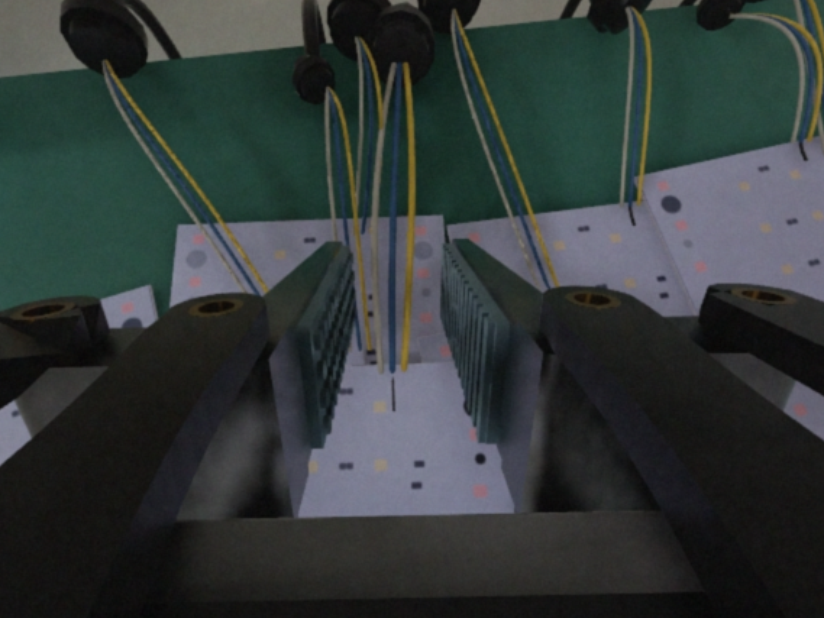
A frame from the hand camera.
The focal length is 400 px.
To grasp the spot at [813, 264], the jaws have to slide right.
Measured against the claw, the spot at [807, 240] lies right.
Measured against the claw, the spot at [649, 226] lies right.
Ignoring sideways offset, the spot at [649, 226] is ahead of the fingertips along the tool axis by 3.0 centimetres.
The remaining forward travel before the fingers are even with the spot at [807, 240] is 2.6 centimetres.
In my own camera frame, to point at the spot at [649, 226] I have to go up.
